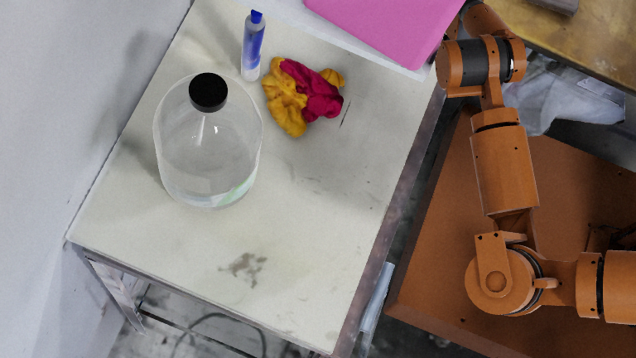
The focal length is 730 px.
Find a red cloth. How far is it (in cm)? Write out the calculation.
Pixel: (320, 94)
Edges: (302, 63), (328, 118)
Size in the image = √((328 - 302)² + (118 - 63)²) = 61 px
Real size ≈ 10.9 cm
Depth = focal length · real size / size in the image = 730 · 10.9 / 61 = 130.4 cm
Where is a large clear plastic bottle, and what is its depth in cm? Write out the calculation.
Pixel: (195, 164)
Edges: (154, 142), (261, 142)
Size in the image = 261 - 154 = 107 px
Real size ≈ 14.9 cm
Depth = focal length · real size / size in the image = 730 · 14.9 / 107 = 101.7 cm
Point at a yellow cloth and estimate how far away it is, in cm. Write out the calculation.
Pixel: (281, 90)
Edges: (267, 108), (296, 91)
Size in the image = √((296 - 267)² + (108 - 91)²) = 34 px
Real size ≈ 5.8 cm
Depth = focal length · real size / size in the image = 730 · 5.8 / 34 = 124.5 cm
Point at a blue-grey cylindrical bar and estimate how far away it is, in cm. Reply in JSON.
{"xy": [380, 296], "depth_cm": 120.0}
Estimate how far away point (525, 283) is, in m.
0.803
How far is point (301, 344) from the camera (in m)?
1.164
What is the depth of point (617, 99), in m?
1.802
